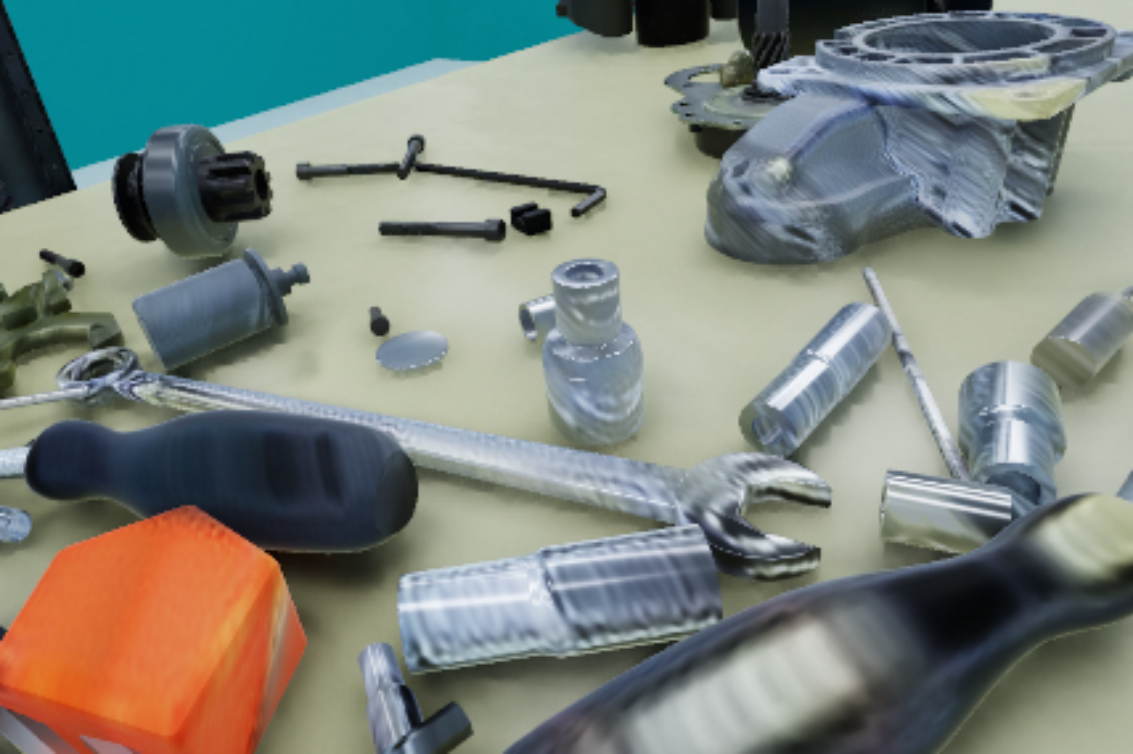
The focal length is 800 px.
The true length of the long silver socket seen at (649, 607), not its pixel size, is 2 in.
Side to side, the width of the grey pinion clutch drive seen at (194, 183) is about 2 in.
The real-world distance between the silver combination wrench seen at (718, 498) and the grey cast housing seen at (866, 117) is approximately 6 in.
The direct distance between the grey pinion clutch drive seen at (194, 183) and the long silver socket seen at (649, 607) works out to 9 in.
